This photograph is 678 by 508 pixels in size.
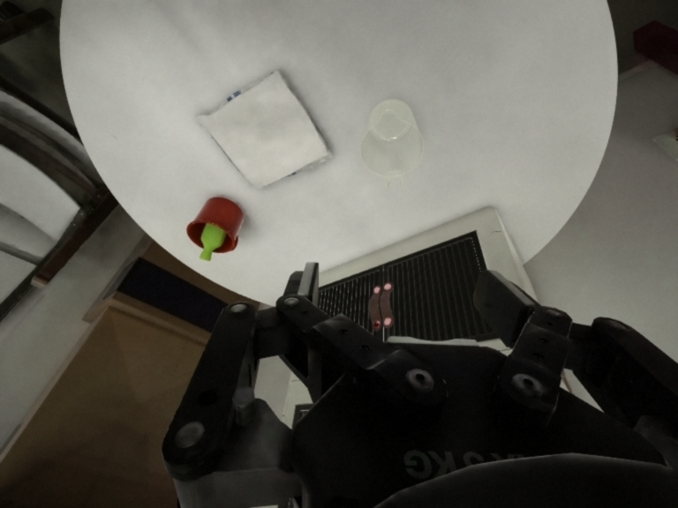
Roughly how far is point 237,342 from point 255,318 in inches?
0.60

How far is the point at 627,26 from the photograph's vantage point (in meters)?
0.887

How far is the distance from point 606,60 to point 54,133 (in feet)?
4.470

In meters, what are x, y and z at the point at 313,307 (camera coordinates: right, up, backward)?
(-0.009, -0.020, -0.108)

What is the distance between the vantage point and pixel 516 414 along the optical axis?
66mm

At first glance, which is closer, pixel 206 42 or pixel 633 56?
pixel 206 42

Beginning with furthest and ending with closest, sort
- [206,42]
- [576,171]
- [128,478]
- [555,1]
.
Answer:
1. [128,478]
2. [576,171]
3. [206,42]
4. [555,1]

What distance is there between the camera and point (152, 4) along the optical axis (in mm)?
356

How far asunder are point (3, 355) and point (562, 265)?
1.762 metres

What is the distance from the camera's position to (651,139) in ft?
2.492

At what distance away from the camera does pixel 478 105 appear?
16.02 inches

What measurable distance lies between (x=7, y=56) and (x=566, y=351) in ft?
6.204

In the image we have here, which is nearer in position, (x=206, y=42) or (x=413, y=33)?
(x=413, y=33)

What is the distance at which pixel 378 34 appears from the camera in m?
0.356

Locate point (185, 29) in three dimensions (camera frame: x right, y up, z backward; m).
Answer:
(-0.196, 0.288, -0.372)

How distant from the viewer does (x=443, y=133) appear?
0.442 metres

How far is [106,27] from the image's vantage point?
1.244ft

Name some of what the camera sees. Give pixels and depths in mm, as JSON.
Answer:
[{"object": "red mug", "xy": [214, 208], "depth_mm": 555}, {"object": "chair", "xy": [27, 197], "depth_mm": 938}, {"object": "clear jug", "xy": [394, 130], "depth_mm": 445}, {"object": "folded towel", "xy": [290, 133], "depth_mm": 446}]
